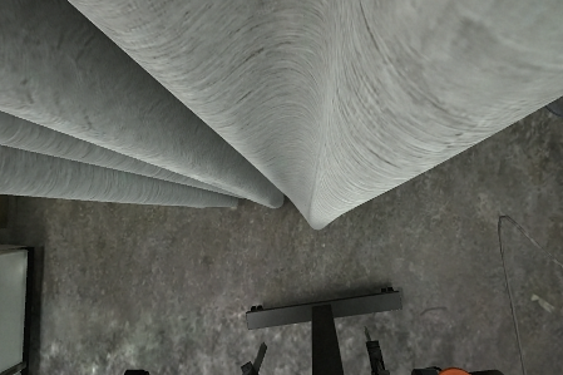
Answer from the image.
How much do the fingers need to go left or right to get in line with point <43, 49> (centimeters)? Answer in a sentence.

The left/right gap between the gripper fingers and point <43, 49> measures 13.6 cm to the left.

What do the fingertips have to move, sideways, up/down and forward/back, to reach point <6, 21> (centimeters)? Answer in a sentence.

The move that takes the tool tip to point <6, 21>, in its own frame, is 13.8 cm to the left, 11.1 cm up and 10.4 cm forward.

what's the forward distance to point <43, 49> from the fingertips along the gripper's pointing direction
(Unit: centimeters) Answer in a sentence.

Depth-wise, along the approach, point <43, 49> lies in front of the fingers by 12.1 cm.

Going by the picture from the wrist, should the gripper shift up or shift down to point at point <43, 49>? Answer in a sentence.

Seen from the hand camera, aiming at point <43, 49> calls for a shift up.

